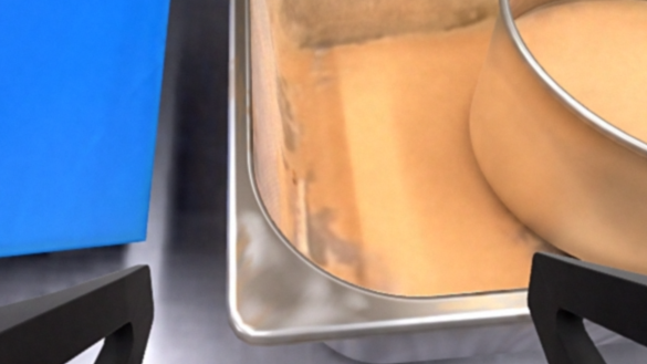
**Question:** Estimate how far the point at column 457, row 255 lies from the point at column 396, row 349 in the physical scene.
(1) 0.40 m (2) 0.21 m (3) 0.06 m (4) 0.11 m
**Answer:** 4

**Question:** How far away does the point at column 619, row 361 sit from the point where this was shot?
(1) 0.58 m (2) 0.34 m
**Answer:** 2

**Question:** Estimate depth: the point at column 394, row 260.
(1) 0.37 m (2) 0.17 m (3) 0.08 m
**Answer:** 1

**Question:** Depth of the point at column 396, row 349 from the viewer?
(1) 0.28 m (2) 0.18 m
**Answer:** 1

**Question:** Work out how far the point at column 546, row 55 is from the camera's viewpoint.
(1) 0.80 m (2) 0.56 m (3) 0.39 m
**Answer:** 3

